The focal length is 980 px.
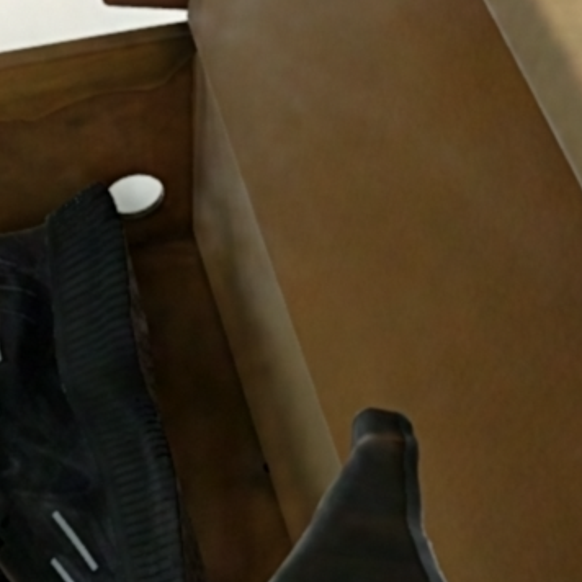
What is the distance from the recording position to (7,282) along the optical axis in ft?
1.264

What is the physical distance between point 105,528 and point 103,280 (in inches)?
4.15

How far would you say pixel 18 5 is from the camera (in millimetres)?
607

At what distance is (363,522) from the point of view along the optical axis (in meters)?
0.082

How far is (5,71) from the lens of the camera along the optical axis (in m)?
0.396

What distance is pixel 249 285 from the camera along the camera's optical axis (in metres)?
0.405

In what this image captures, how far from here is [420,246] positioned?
22.5cm

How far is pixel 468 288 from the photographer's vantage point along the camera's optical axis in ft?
0.671

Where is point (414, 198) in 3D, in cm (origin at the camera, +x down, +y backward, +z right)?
(-2.0, -22.6, 2.8)

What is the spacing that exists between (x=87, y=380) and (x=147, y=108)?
14.3cm

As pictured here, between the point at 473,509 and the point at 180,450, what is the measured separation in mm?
239

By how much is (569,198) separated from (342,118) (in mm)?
106

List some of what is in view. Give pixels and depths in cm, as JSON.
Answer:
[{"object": "black shoe", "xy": [95, 492], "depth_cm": 31.6}]

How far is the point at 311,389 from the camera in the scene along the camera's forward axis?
32.6 cm

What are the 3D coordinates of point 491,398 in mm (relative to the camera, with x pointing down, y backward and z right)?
(22, -199, 41)
